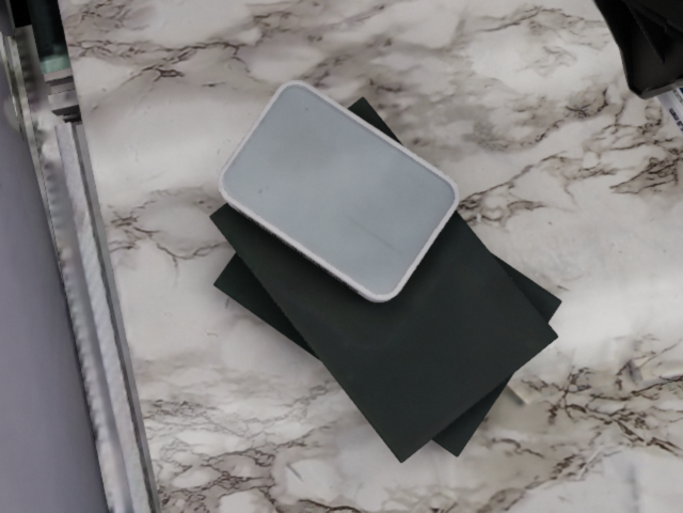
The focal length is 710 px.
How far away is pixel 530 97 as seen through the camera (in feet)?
1.388

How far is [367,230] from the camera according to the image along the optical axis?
0.338 m

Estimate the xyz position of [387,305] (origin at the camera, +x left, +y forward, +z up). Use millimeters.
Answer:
(-23, 358, -24)

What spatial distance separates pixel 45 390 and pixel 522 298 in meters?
0.267

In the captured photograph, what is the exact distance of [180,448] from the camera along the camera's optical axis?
1.326 feet

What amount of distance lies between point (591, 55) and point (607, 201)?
0.288 feet

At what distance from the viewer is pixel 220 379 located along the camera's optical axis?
40.8 centimetres

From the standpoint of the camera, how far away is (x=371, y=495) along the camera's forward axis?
40.3 cm

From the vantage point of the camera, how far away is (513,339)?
0.357 meters

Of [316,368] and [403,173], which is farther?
[316,368]

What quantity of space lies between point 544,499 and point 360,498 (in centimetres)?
10.4

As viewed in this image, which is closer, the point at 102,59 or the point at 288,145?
the point at 288,145

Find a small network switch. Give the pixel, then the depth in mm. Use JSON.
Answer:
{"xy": [317, 184], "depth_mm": 340}

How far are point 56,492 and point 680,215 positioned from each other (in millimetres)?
385

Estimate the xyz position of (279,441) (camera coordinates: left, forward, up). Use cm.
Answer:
(3.6, 40.5, -10.6)

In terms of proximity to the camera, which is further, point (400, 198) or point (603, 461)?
point (603, 461)

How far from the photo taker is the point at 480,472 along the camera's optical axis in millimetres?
405

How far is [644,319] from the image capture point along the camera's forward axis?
413mm
